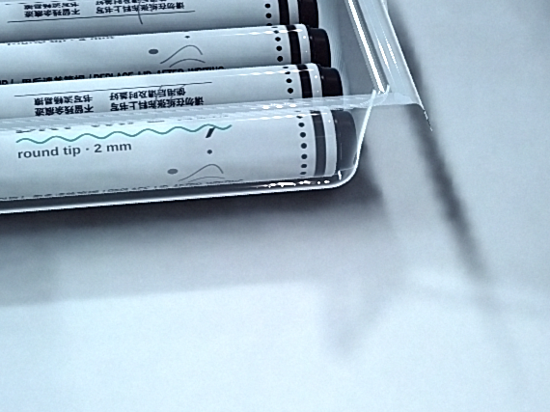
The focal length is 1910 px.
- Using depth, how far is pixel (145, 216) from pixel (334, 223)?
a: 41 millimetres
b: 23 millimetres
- a
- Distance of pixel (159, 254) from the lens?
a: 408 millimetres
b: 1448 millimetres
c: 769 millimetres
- a
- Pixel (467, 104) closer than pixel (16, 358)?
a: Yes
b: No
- b
